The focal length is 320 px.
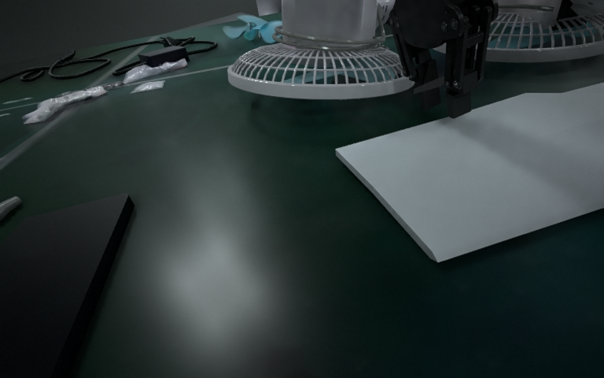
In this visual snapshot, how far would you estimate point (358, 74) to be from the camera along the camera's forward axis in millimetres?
372

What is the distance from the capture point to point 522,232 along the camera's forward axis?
0.555 feet

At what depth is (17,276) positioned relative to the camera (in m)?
0.189

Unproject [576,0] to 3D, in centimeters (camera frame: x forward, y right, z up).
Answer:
(31.6, 26.9, 18.5)

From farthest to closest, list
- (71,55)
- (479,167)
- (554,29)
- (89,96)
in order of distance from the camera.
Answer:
(71,55)
(89,96)
(554,29)
(479,167)

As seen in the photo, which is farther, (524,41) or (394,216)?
(524,41)

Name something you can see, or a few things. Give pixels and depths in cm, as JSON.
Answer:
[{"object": "white tissue", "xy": [43, 106], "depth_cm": 49.8}, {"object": "light blue fan blade", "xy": [248, 30], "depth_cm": 70.2}, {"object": "white desk fan", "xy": [325, 27], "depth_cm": 31.7}, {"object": "white sheet", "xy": [443, 205], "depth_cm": 18.8}]

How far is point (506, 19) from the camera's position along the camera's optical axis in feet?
1.221

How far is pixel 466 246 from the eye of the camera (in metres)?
0.166

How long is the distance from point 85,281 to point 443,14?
260 millimetres

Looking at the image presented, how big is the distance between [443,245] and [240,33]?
26.28 inches

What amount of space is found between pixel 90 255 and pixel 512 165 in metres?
0.270

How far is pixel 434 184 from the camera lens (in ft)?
0.665

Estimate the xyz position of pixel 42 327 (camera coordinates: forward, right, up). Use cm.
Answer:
(15.7, -12.7, -6.7)

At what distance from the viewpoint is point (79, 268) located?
187 millimetres

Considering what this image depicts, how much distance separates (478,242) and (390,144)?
106 mm

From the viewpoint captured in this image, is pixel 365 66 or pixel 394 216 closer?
pixel 394 216

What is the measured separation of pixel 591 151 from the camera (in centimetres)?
20.7
